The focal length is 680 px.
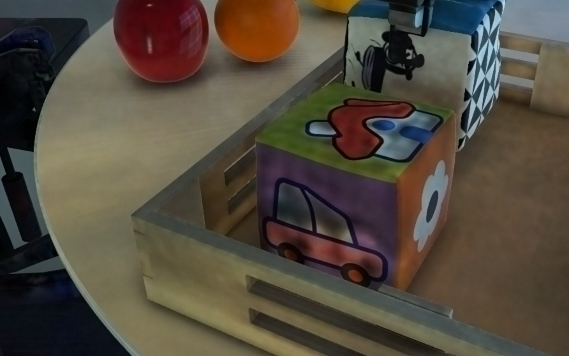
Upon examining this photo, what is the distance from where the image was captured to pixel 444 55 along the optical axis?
0.390 m

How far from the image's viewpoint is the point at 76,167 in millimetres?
463

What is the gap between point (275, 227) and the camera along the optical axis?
0.343m

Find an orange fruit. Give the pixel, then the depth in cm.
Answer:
(252, 9), 54.4 cm

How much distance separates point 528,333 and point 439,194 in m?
0.079

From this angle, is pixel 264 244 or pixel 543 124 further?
pixel 543 124

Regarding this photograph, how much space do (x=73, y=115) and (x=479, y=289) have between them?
0.334 metres

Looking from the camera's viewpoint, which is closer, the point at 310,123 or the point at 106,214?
the point at 310,123

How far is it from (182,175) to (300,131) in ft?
0.222

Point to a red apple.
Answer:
(173, 47)

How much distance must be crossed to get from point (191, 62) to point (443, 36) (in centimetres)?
23.4

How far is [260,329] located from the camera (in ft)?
1.033

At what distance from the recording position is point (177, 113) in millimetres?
521

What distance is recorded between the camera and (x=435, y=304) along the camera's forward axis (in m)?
0.268

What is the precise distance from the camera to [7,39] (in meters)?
0.710

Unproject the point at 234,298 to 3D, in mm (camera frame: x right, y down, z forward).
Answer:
(-23, 55, 313)

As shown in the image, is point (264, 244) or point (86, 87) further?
point (86, 87)

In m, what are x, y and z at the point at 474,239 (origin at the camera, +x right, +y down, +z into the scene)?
(0.106, 0.034, 0.376)

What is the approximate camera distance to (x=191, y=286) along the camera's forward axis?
0.327 m
